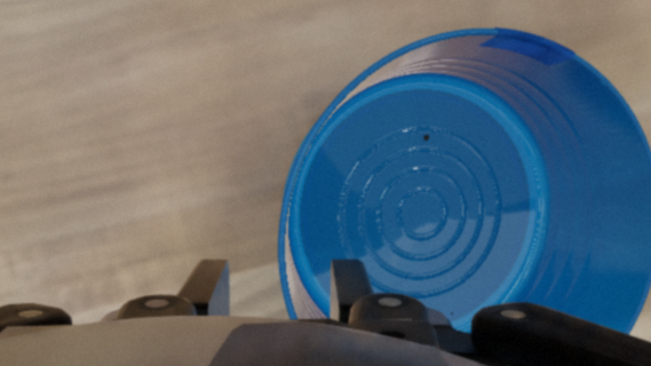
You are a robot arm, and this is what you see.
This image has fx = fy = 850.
Query: Tell me the distance from the camera to pixel (193,172).
Result: 0.27 meters or so.
Query: Tell me the distance from the camera to pixel (37,30).
Result: 0.25 meters or so.
Query: Tell me the distance from the camera to pixel (564,26).
Result: 0.30 meters or so.
Query: Tell me the distance from the camera to pixel (275,230).
Result: 0.28 meters or so.
Query: Tell me the distance from the camera to pixel (105,340).
Result: 0.04 meters or so.
Query: Tell me the distance from the camera to pixel (276,47).
Result: 0.27 meters or so.
Query: How long would a straight line from pixel (276,47) to pixel (193,172) be?
Result: My estimate is 0.05 meters.
